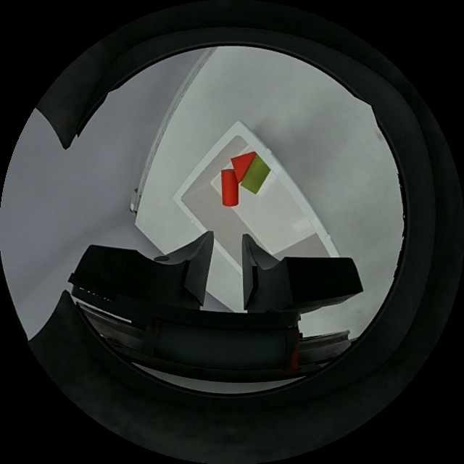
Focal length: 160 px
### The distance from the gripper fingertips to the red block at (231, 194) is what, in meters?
0.090 m

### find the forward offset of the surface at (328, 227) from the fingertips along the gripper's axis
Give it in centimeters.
5.2 cm

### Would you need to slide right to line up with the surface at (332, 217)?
yep

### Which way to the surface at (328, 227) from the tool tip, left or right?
right

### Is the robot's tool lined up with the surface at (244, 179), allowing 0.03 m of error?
yep

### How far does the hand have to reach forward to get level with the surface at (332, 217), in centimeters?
5.8 cm

